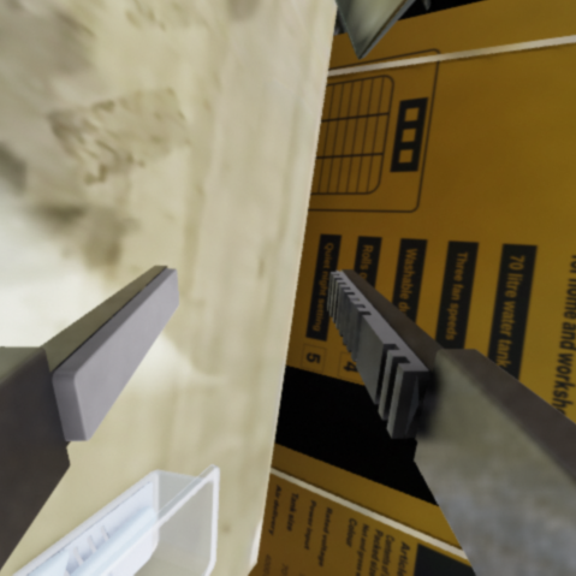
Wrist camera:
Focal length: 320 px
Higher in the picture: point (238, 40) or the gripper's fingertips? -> point (238, 40)
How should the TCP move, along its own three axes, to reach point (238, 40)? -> left: 0.021 m / up: 0.181 m / forward: 0.346 m
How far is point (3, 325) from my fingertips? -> 0.198 m
